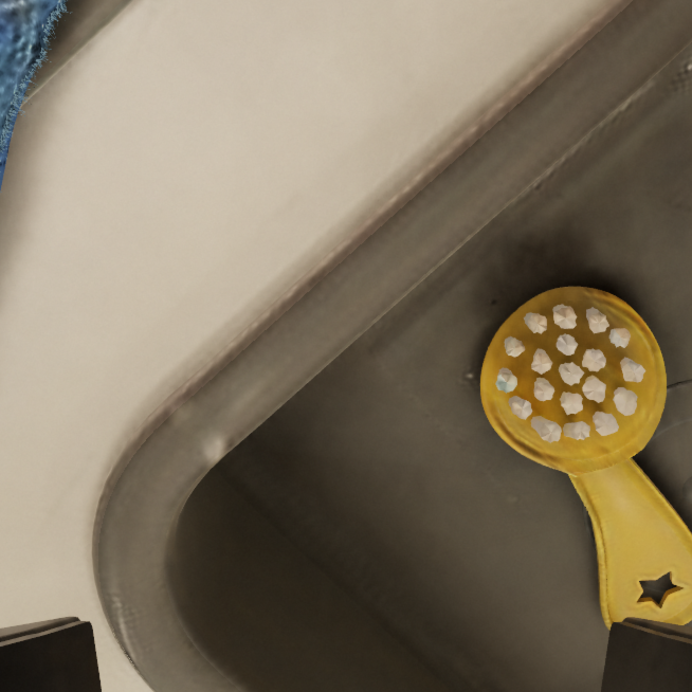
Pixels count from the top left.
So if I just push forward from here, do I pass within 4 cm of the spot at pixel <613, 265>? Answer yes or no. no
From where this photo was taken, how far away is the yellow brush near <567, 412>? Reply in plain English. From the lens, the yellow brush near <567, 412> is about 24.2 cm away.
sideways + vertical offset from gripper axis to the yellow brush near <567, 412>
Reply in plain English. To line the gripper up with the yellow brush near <567, 412> in its own frame, it should move 4.7 cm to the right and 4.9 cm down.
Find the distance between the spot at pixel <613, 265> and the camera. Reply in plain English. The range from the camera to the spot at pixel <613, 265> is 26.0 cm.
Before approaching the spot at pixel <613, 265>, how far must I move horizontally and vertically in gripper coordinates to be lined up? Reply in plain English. To line the gripper up with the spot at pixel <613, 265> in its own frame, it should move 6.1 cm to the right and 3.0 cm down.
